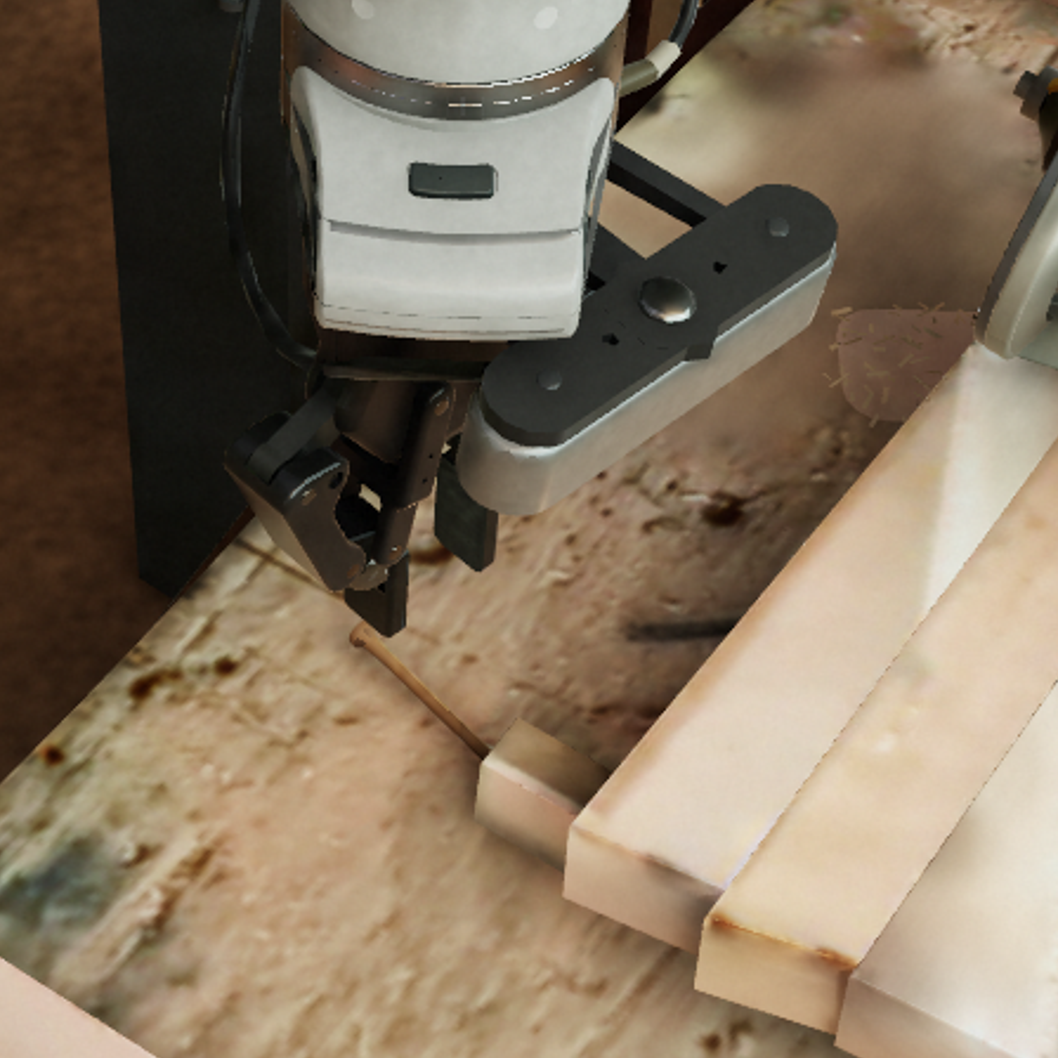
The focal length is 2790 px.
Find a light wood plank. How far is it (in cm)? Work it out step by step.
Pixel: (823, 858)
Edges: (916, 629), (1037, 708)
Apparent span = sqrt((1037 - 916)^2 + (708 - 629)^2) = 145 px
Physical span ≈ 4.2 cm
Depth = focal length * physical span / apparent span = 2790 * 4.2 / 145 = 80.8 cm
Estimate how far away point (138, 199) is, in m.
1.617
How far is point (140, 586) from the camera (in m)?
1.866
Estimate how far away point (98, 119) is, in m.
2.217
